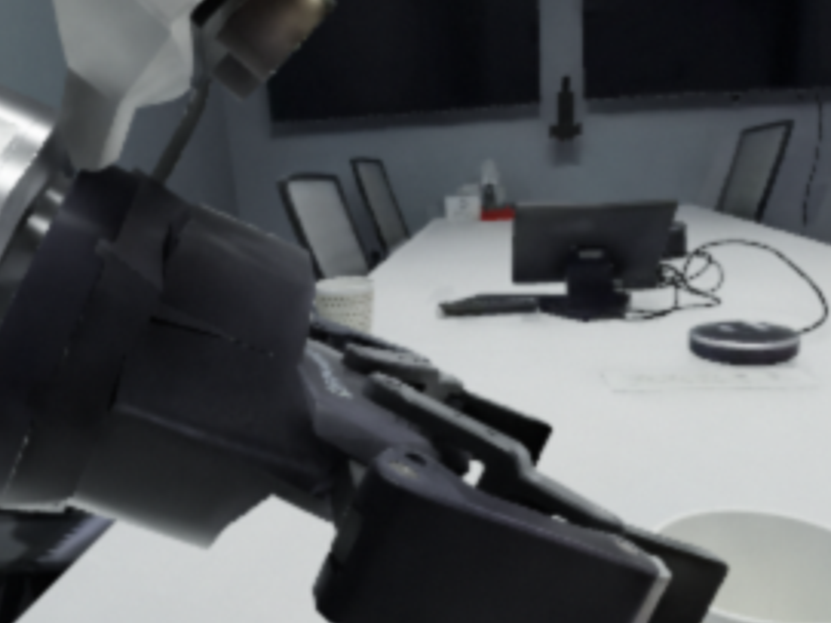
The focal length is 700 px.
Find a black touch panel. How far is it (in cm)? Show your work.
Position in the image: (556, 250)
Edge pixels: (512, 260), (661, 260)
Apparent span = 661 − 512 = 149 px
Physical span ≈ 26.2 cm
Distance = focal length × physical span ÷ apparent span = 700 × 26.2 ÷ 149 = 123.1 cm
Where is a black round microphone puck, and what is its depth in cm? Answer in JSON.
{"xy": [703, 345], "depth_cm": 89.8}
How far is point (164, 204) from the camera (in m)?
0.144
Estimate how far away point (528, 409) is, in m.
0.771
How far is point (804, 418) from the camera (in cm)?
70.5
